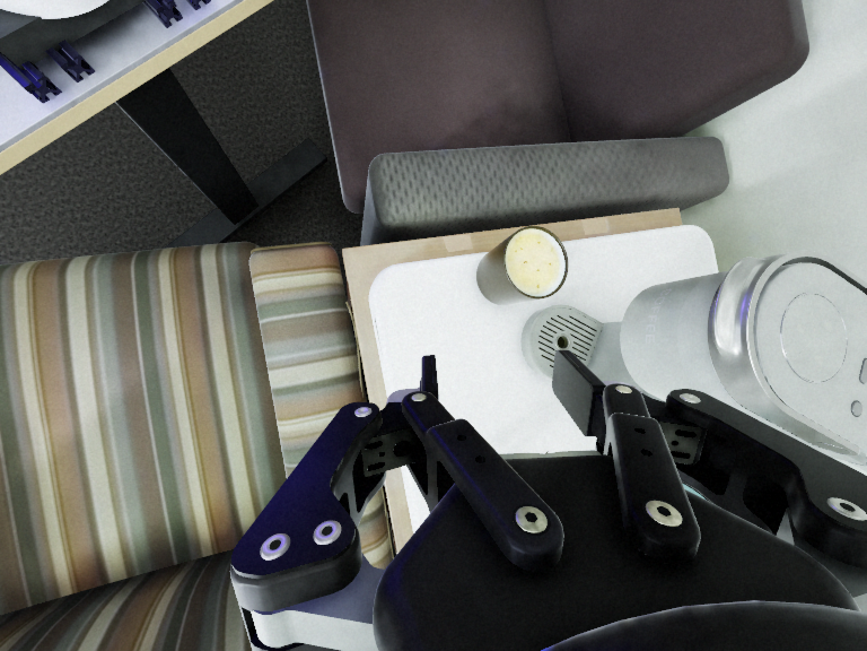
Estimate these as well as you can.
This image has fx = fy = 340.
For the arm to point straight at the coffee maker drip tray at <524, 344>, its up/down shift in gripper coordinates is 10.9 centimetres down.
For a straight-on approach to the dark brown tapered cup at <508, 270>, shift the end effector 6.7 centimetres right and 0.5 centimetres up.
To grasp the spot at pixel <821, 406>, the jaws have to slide right.
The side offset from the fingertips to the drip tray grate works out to 17.1 centimetres right.
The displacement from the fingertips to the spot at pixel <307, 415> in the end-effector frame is 19.9 centimetres left, 20.1 centimetres down and 27.2 centimetres forward.
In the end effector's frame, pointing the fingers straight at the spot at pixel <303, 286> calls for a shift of 20.9 centimetres left and 3.3 centimetres down.
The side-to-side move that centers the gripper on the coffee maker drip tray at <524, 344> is 10.9 centimetres right.
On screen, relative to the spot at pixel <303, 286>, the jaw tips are lower.
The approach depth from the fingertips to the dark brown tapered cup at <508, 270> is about 25.3 centimetres.
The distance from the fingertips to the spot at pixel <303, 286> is 40.6 centimetres.
